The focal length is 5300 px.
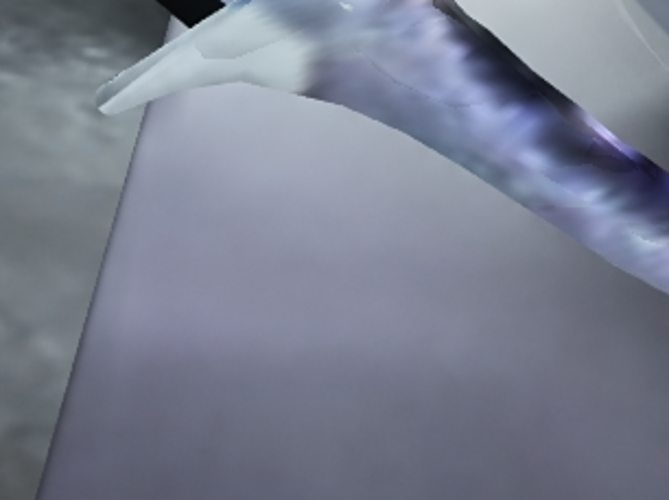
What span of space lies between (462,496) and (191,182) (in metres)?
0.063

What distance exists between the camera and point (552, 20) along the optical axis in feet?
2.246

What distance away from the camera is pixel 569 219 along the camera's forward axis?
20.04 inches

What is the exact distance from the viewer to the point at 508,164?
19.92 inches

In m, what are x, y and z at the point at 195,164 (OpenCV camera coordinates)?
(-0.017, -0.011, 0.667)

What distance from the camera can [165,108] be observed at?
0.674 metres

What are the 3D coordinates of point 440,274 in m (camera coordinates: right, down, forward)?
(0.013, 0.003, 0.652)

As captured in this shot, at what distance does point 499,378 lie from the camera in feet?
2.099

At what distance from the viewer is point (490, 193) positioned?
66.2cm

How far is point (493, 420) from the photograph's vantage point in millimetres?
635

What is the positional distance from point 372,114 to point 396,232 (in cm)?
15.1

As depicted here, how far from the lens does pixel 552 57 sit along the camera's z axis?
2.230 feet

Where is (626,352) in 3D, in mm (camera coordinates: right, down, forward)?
(35, 12, 643)

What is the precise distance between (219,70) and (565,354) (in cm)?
14.3

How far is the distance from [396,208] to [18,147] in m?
1.076

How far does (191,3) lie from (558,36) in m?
0.143

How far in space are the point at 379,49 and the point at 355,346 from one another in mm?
148

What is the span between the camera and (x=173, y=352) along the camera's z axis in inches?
25.34
